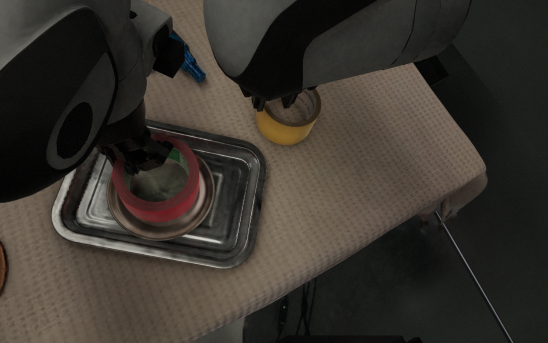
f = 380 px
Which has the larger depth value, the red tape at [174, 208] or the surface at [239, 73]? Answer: The red tape at [174, 208]
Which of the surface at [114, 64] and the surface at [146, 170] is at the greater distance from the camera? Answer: The surface at [146, 170]
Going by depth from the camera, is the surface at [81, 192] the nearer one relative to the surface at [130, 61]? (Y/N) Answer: N
